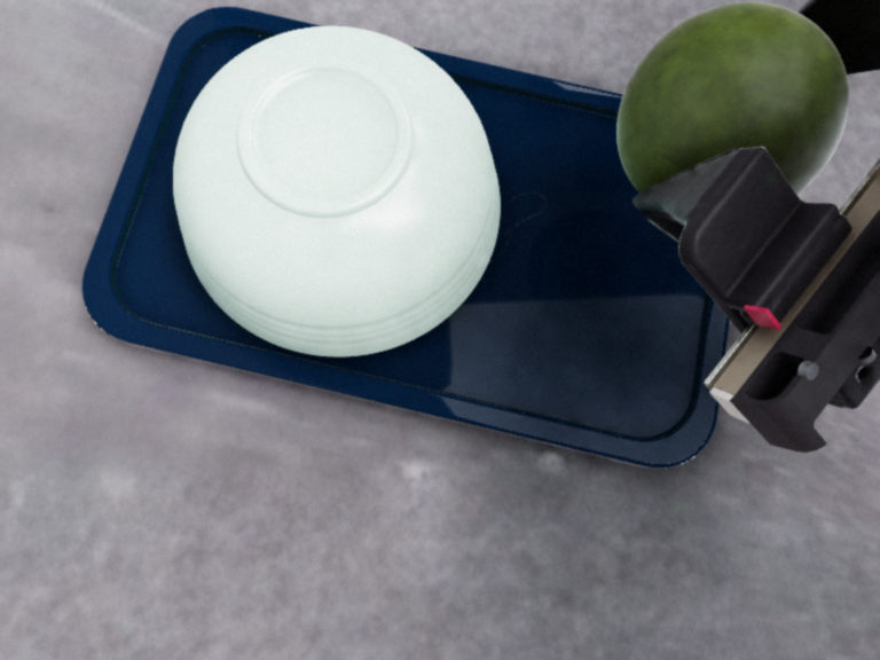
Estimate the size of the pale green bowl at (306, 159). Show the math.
Actual size ≈ 12.4 cm
Edges: (295, 29), (376, 352)
Apparent size = √((376 - 295)² + (352 - 29)²) = 333 px
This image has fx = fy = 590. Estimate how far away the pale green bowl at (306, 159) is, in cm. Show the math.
Depth = focal length · actual size / apparent size = 590 · 12.4 / 333 = 22.0 cm
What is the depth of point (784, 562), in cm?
24.6
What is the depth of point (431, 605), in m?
0.24
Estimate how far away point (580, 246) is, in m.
0.26
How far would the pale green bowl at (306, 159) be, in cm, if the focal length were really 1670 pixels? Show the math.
Depth = focal length · actual size / apparent size = 1670 · 12.4 / 333 = 62.2 cm
